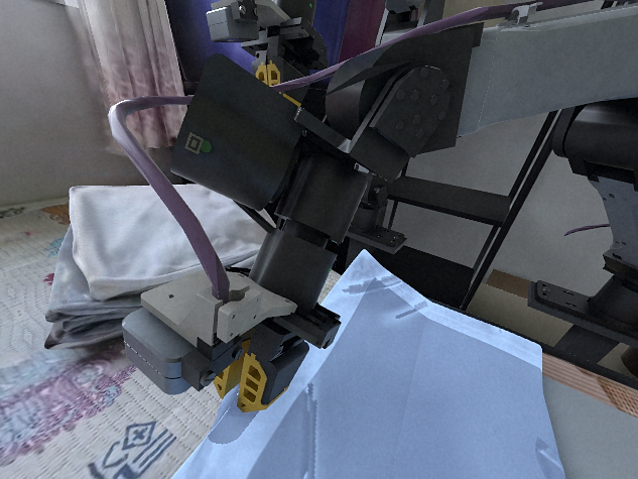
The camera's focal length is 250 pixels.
So how much further back is the folded grey clothing near (57, 333) than the spot at (289, 329), then? Round it.
It's 12 centimetres farther away.

What's the camera's distance to the spot at (147, 314)? Round it.
11 centimetres or so.

Distance of the spot at (348, 112) from the lens? Round it.
The camera is 15 centimetres from the spot at (348, 112).

For the log: distance between the spot at (202, 138) and the folded grey clothing near (57, 333)? Round it.
Best guess: 34 centimetres.

Quick one: depth of the spot at (297, 425)? Round it.
Depth: 19 centimetres.

Checking: how far is the spot at (600, 122) from my camera right now? Round it.
24 centimetres or so.

